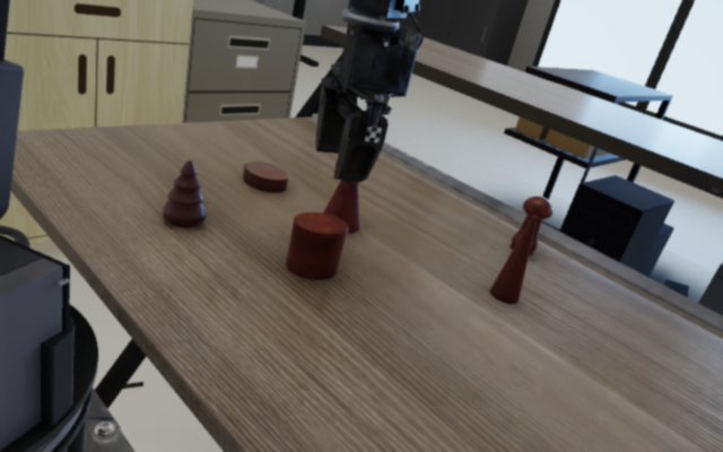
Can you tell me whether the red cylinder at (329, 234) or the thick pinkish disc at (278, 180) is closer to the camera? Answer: The red cylinder, I think.
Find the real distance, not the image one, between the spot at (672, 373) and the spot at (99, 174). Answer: Straight line: 49.7 cm.
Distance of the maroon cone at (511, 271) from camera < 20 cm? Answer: No.
